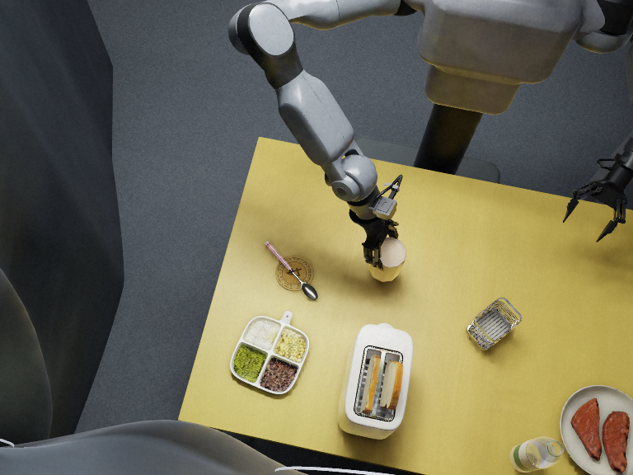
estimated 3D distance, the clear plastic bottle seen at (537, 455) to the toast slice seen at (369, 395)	1.2 ft.
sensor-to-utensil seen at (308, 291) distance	5.5 ft.
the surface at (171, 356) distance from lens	7.8 ft.
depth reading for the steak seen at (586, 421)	5.1 ft.
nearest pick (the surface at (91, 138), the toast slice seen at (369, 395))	The toast slice seen at (369, 395).
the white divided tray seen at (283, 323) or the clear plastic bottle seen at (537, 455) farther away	The white divided tray.
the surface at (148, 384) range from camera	7.6 ft.
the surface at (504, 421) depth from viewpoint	5.2 ft.
